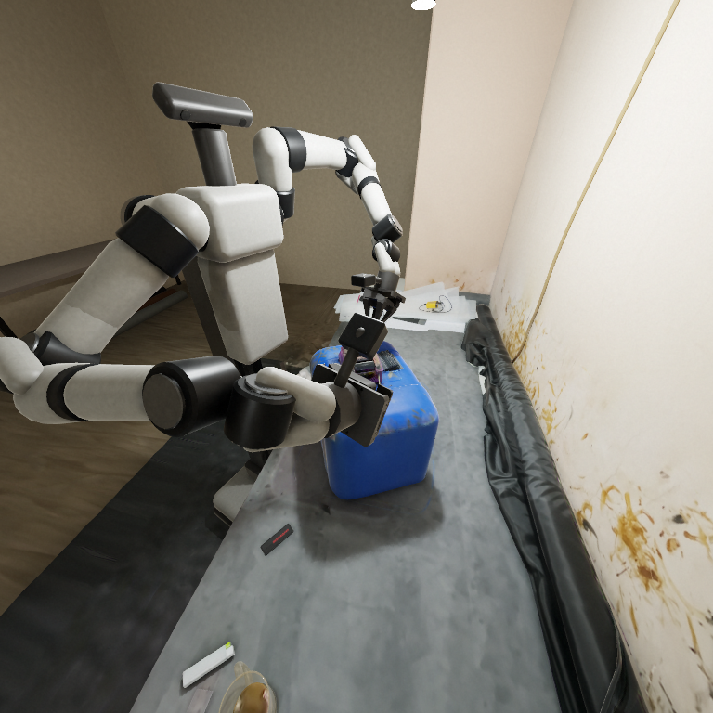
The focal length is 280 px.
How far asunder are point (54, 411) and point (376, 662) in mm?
573

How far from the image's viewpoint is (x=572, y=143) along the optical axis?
0.792 meters

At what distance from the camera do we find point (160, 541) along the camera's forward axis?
1.192 m

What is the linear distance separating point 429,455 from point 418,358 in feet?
1.774

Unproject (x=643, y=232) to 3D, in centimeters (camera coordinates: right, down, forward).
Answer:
(51.9, -22.4, 49.7)

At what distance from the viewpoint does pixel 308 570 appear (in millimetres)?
537

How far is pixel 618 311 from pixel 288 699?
86.2cm

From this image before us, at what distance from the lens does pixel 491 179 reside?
3.962 ft

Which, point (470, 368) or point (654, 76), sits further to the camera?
point (470, 368)

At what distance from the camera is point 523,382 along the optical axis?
92.8 cm

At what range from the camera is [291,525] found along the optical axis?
60.4cm

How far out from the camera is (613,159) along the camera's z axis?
60.6cm

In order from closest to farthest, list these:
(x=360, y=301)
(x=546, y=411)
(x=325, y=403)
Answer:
1. (x=325, y=403)
2. (x=546, y=411)
3. (x=360, y=301)

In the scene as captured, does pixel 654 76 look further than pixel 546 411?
No

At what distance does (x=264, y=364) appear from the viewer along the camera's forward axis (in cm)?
225.3

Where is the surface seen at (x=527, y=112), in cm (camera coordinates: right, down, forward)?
(66.5, -94.6, 106.9)

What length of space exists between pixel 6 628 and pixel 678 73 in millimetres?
2346
